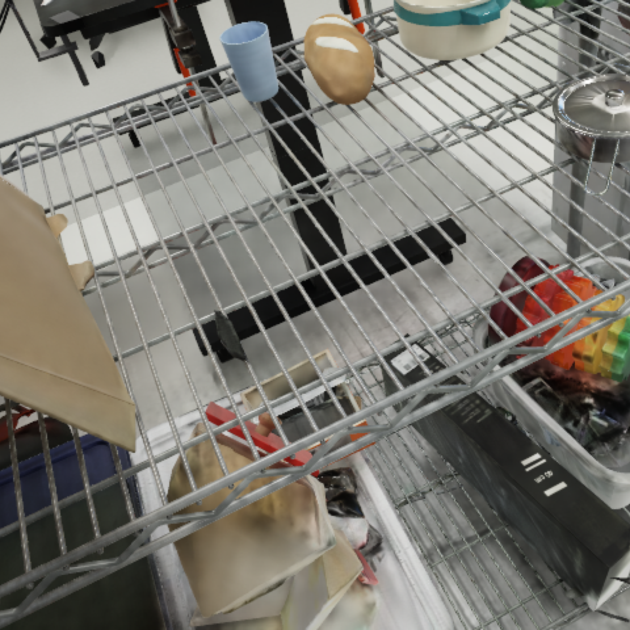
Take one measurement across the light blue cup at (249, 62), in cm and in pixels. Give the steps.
Real size ≈ 4.4 cm
Endpoints: (232, 70), (272, 53)
Apparent size = √((272 - 232)² + (70 - 53)²) = 43 px
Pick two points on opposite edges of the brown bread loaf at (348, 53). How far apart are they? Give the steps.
Real size ≈ 6.5 cm
Endpoints: (312, 73), (368, 43)
Apparent size = √((368 - 312)² + (73 - 43)²) = 64 px
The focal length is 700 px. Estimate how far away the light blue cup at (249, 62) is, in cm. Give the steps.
Depth = focal length · real size / apparent size = 700 · 4.4 / 43 = 71.6 cm
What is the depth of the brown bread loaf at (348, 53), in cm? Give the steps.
Depth = focal length · real size / apparent size = 700 · 6.5 / 64 = 71.1 cm
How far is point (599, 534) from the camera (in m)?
0.842
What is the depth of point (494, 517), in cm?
115.6
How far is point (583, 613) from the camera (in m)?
0.919
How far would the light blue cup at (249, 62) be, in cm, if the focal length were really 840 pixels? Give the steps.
Depth = focal length · real size / apparent size = 840 · 4.4 / 43 = 86.0 cm
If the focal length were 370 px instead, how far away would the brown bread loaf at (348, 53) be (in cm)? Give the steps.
Depth = focal length · real size / apparent size = 370 · 6.5 / 64 = 37.6 cm
